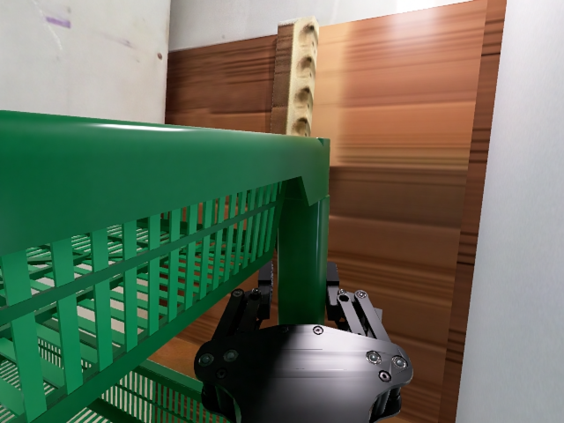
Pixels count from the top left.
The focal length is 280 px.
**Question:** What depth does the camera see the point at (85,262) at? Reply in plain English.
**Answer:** Measured from the camera, the point at (85,262) is 5.0 inches away.

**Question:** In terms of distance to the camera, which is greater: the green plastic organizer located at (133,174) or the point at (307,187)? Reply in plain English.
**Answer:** Of the green plastic organizer located at (133,174) and the point at (307,187), the more remote from the camera is the point at (307,187).

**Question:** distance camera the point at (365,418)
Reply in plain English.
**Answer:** The distance from the camera to the point at (365,418) is 3.9 inches.

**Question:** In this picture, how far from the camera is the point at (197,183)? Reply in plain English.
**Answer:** The point at (197,183) is at a depth of 2.2 inches.

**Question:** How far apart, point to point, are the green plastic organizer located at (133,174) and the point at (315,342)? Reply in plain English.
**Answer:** distance from the green plastic organizer located at (133,174) to the point at (315,342) is roughly 4.3 inches

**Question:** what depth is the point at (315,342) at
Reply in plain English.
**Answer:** The point at (315,342) sits 4.9 inches from the camera.

